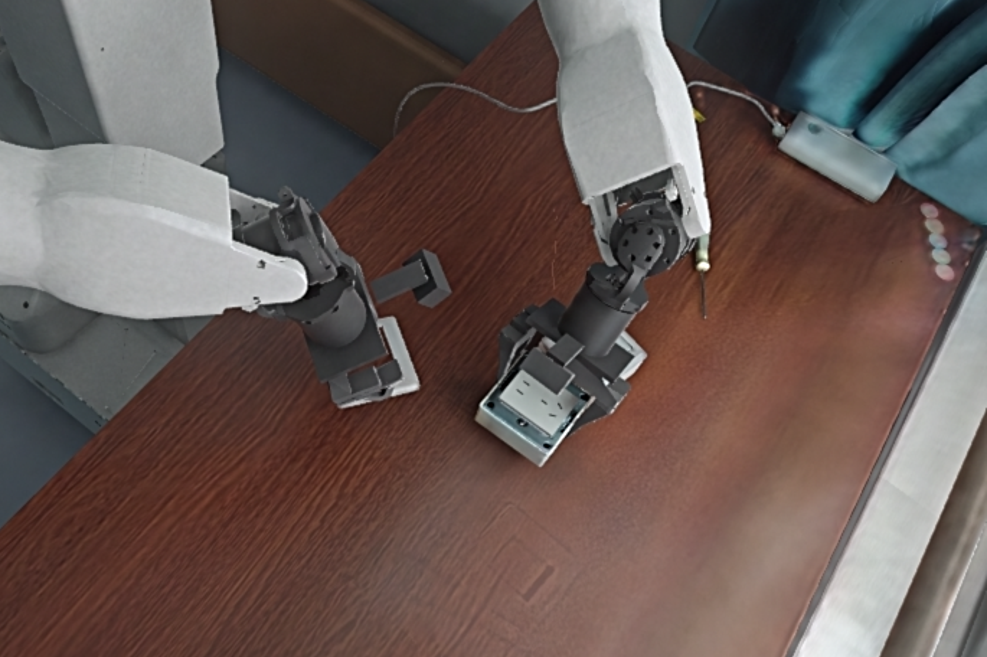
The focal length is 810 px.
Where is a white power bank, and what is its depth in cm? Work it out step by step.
Location: (810, 136)
Edges: (788, 129), (887, 184)
Apparent size = sqrt((887 - 788)^2 + (184 - 129)^2) = 113 px
Actual size: about 14.9 cm
Distance = focal length * actual size / apparent size = 810 * 14.9 / 113 = 106.8 cm
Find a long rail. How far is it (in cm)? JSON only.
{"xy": [935, 588], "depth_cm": 70.3}
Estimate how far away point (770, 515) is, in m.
0.886
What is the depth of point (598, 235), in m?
0.722
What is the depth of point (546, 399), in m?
0.823
